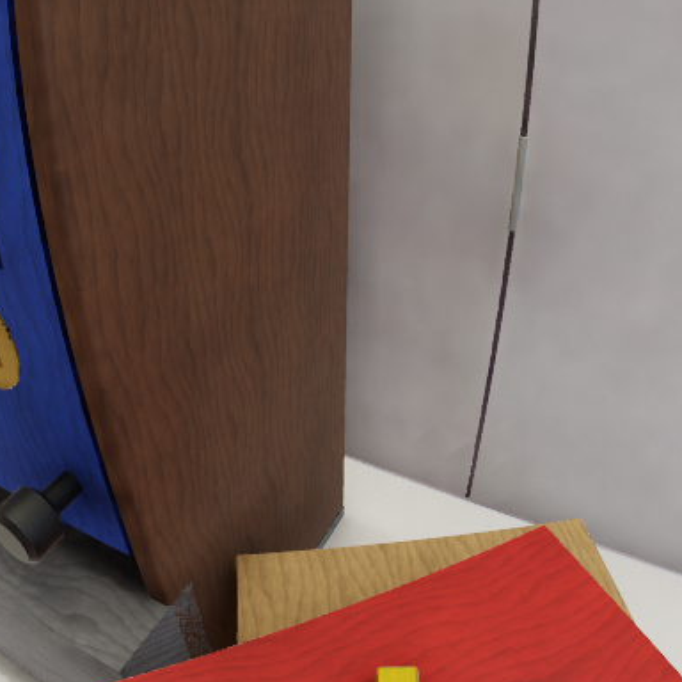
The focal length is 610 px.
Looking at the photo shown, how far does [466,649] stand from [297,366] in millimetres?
131

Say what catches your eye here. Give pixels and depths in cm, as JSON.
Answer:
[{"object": "closet", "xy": [52, 311], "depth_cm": 13.7}]

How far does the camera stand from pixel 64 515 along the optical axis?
18.9 cm

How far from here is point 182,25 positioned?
0.136m

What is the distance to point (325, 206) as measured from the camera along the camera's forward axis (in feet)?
0.780

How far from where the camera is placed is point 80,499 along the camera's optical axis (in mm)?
177

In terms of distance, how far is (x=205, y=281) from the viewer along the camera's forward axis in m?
0.174

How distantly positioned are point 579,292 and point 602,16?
12.8 cm

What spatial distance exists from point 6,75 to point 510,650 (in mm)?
194

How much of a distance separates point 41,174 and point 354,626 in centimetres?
14.4

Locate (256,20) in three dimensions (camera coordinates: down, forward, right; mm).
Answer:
(-96, 163, -25)

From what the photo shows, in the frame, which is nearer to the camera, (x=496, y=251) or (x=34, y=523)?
(x=34, y=523)

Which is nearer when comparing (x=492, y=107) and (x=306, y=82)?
(x=306, y=82)

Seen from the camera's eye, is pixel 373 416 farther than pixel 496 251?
Yes

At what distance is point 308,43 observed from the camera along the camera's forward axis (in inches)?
7.61

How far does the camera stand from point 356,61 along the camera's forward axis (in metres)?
0.278

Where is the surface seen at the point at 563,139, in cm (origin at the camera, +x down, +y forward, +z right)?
(-9.1, 24.7, 9.7)

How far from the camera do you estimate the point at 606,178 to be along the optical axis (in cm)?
24.5
